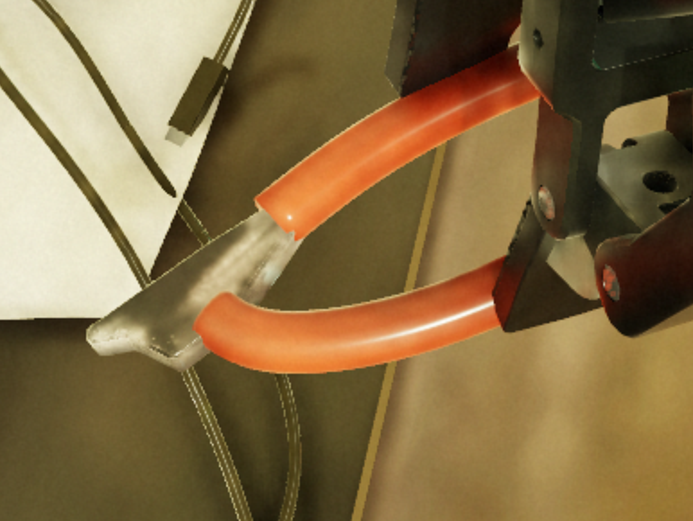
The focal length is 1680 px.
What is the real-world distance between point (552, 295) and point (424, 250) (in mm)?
220

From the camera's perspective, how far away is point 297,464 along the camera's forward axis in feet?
1.499

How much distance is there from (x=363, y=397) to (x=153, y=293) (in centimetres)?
19.0

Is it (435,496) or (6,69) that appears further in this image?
(6,69)

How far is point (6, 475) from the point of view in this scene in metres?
0.479

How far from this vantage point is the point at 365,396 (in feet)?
1.564

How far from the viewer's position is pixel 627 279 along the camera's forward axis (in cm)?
22.3

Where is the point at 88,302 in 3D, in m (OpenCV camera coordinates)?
(-0.075, 0.012, 0.490)

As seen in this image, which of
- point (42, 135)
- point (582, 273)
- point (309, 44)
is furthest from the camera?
point (309, 44)

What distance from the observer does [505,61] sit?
0.302 metres

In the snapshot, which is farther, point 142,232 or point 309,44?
point 309,44

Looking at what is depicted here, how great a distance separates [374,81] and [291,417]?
0.381ft

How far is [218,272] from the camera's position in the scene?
11.55 inches

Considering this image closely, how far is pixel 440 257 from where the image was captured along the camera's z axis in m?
0.493

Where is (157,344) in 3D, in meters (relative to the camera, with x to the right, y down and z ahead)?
(-0.033, 0.014, 0.289)

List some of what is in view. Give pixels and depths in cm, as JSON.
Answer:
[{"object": "usb cable", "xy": [135, 263], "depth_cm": 44.4}, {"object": "red handled pliers", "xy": [397, 132], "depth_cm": 29.9}]

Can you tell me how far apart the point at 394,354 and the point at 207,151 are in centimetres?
24.6

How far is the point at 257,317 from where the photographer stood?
28.6 cm
